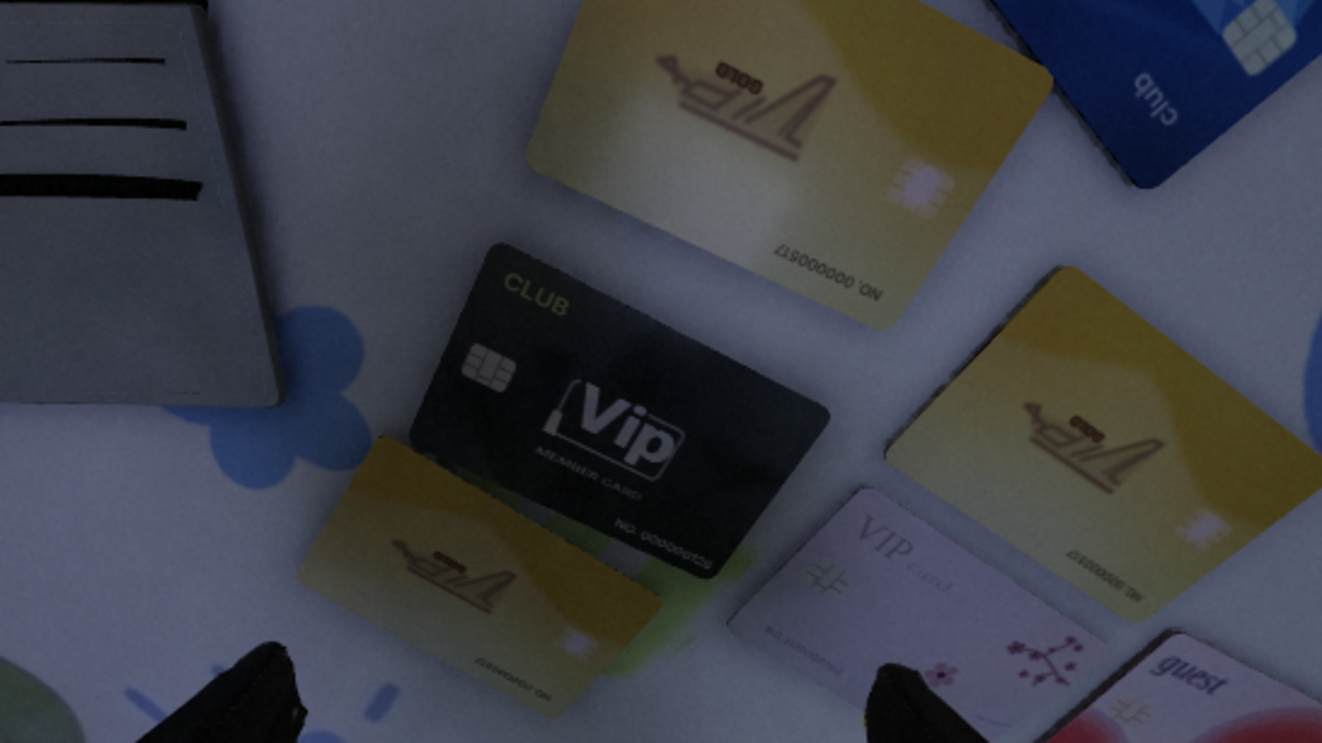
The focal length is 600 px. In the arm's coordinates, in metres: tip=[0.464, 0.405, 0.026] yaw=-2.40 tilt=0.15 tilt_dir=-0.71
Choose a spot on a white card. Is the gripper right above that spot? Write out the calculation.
White card: pixel (1214, 710)
Going straight down, the gripper lands at: (590, 494)
Offset right in the picture ≈ 0.169 m
Offset up in the picture ≈ -0.060 m
Picture right, in the arm's axes = (cos(yaw), sin(yaw)) = (cos(-2.40), sin(-2.40)) = (-0.737, -0.675)
Picture up, in the arm's axes = (-sin(yaw), cos(yaw)) = (0.675, -0.737)
Move = offset right × picture right + offset up × picture up = 0.169 × (-0.737, -0.675) + (-0.060) × (0.675, -0.737) = (-0.165, -0.070) m
Goal = tip + move = (0.464, 0.405) + (-0.165, -0.070) = (0.299, 0.335) m
Distance to move = √((-0.165)² + (-0.070)²) = 0.179 m
Lined up (within 0.02 m)? 0.179 ≥ 0.02, so no
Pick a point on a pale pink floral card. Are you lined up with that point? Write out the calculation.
Pale pink floral card: pixel (930, 584)
Going straight down, the gripper lands at: (590, 494)
Offset right in the picture ≈ 0.087 m
Offset up in the picture ≈ -0.022 m
Picture right, in the arm's axes = (cos(yaw), sin(yaw)) = (cos(-2.40), sin(-2.40)) = (-0.737, -0.675)
Picture up, in the arm's axes = (-sin(yaw), cos(yaw)) = (0.675, -0.737)
Move = offset right × picture right + offset up × picture up = 0.087 × (-0.737, -0.675) + (-0.022) × (0.675, -0.737) = (-0.079, -0.043) m
Goal = tip + move = (0.464, 0.405) + (-0.079, -0.043) = (0.385, 0.362) m
Distance to move = √((-0.079)² + (-0.043)²) = 0.090 m
Lined up (within 0.02 m)? 0.090 ≥ 0.02, so no
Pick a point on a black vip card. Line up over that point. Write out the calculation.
Black vip card: pixel (679, 410)
Going straight down, the gripper lands at: (590, 494)
Offset right in the picture ≈ 0.020 m
Offset up in the picture ≈ 0.024 m
Picture right, in the arm's axes = (cos(yaw), sin(yaw)) = (cos(-2.40), sin(-2.40)) = (-0.737, -0.675)
Picture up, in the arm's axes = (-sin(yaw), cos(yaw)) = (0.675, -0.737)
Move = offset right × picture right + offset up × picture up = 0.020 × (-0.737, -0.675) + 0.024 × (0.675, -0.737) = (0.001, -0.031) m
Goal = tip + move = (0.464, 0.405) + (0.001, -0.031) = (0.465, 0.374) m
Distance to move = √(0.001² + (-0.031)²) = 0.031 m
Lined up to begin with (within 0.02 m)? 0.031 ≥ 0.02, so no
